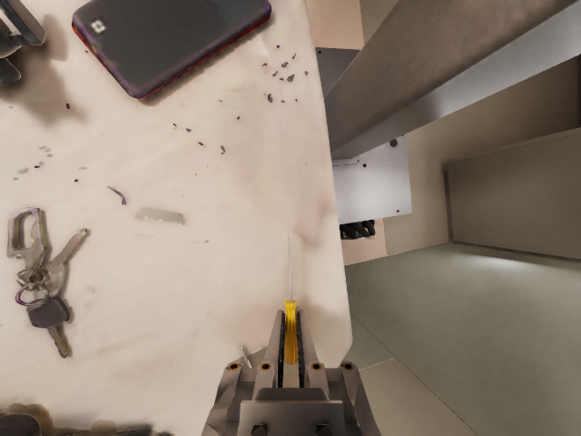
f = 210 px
Of the spot at pixel (81, 371) and the spot at pixel (369, 66), the one nearer the lens is the spot at pixel (81, 371).
The grey jagged blade at (153, 212) sits 20.3cm from the camera.
The segment joining the grey jagged blade at (153, 212) and the red phone at (198, 64) has a length of 15.1cm.
Of the red phone at (198, 64) and the spot at pixel (456, 220), the one nearer the lens is the red phone at (198, 64).
The spot at pixel (54, 74) has a depth from the camera of 18.3cm.
